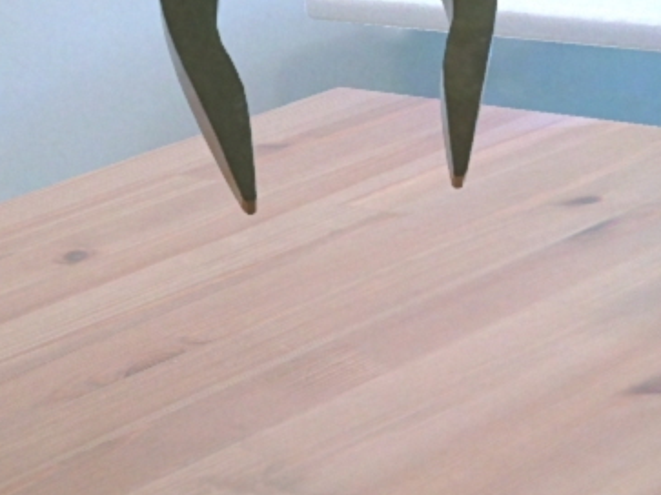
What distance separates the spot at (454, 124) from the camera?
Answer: roughly 28.6in
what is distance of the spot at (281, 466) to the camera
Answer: roughly 32.9in
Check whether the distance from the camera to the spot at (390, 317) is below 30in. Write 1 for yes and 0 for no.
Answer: 0
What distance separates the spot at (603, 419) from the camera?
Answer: roughly 33.4in
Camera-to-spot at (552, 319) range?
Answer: roughly 37.7in
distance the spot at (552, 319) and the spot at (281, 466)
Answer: roughly 6.7in
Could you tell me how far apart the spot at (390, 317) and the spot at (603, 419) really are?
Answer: roughly 6.2in
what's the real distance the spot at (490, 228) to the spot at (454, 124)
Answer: roughly 14.4in
